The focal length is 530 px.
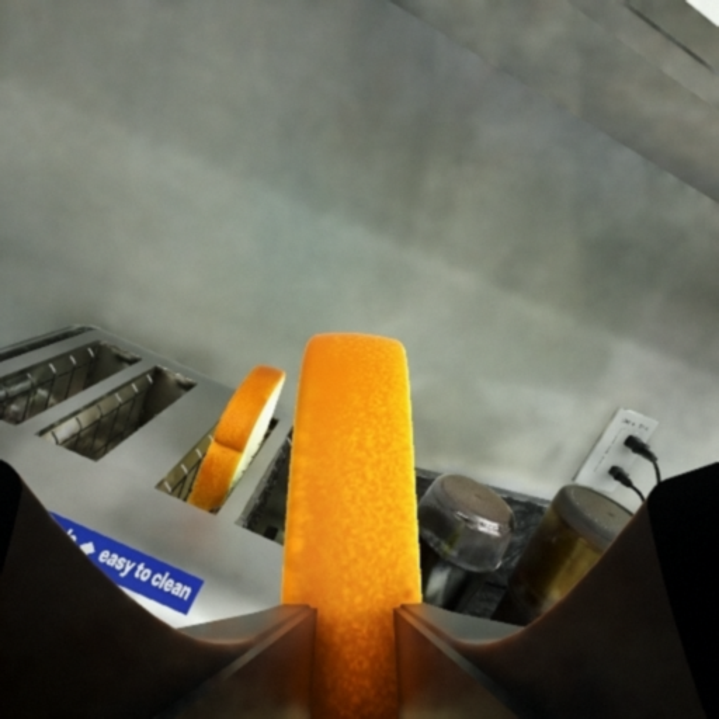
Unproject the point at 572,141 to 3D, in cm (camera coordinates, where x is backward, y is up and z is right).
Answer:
(-50.8, 21.1, 20.5)

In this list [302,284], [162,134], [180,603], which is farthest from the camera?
[302,284]

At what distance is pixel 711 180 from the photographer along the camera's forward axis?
20.00 inches

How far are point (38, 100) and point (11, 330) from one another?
18.9cm

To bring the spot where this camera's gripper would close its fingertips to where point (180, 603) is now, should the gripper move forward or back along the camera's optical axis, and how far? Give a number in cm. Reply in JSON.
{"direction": "forward", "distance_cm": 12.5}

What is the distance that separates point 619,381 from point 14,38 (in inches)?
26.63

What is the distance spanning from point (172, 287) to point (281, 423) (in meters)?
0.17

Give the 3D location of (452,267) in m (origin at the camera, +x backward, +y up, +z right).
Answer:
(-0.531, 0.093, 0.094)

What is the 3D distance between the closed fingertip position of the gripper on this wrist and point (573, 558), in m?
0.39

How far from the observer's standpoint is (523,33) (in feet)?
1.22

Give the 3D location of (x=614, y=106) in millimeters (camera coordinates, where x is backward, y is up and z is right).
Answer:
(-430, 207, 208)

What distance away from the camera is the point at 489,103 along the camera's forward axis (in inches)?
18.73

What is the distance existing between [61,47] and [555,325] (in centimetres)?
51.9

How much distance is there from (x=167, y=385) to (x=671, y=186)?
1.767 feet

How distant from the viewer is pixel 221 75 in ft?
1.37

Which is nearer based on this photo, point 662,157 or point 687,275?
point 662,157

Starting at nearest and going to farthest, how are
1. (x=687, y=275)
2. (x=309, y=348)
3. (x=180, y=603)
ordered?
1. (x=309, y=348)
2. (x=180, y=603)
3. (x=687, y=275)

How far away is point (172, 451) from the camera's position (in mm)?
307

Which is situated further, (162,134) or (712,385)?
(712,385)

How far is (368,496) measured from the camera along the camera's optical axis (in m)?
0.08

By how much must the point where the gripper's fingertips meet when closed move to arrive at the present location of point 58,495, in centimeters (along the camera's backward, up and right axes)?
(-14.1, -1.3, -13.7)

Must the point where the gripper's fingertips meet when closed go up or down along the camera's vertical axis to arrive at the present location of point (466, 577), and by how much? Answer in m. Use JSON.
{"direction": "down", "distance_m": 0.128}

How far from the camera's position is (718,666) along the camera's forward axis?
3.3 cm

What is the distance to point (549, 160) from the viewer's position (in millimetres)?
511

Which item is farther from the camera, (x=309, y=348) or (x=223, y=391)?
(x=223, y=391)

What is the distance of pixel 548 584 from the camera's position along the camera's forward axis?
0.44m

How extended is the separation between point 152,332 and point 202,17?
0.851 feet
